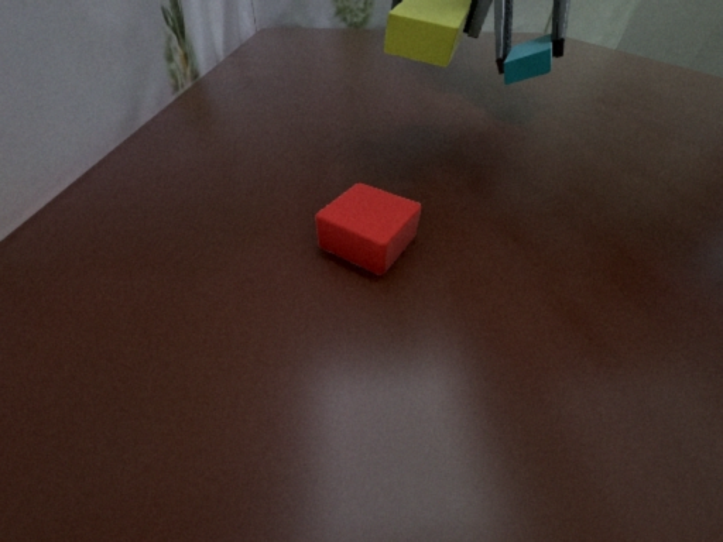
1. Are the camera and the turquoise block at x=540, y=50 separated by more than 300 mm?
no
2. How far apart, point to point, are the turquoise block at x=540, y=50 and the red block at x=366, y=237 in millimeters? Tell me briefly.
I'd say 208 mm.
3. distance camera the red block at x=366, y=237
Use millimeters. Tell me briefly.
95 mm from the camera.
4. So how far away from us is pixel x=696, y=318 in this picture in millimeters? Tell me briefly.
It's 94 mm away.
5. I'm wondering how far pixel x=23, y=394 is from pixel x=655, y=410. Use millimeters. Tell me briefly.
Looks like 159 mm.
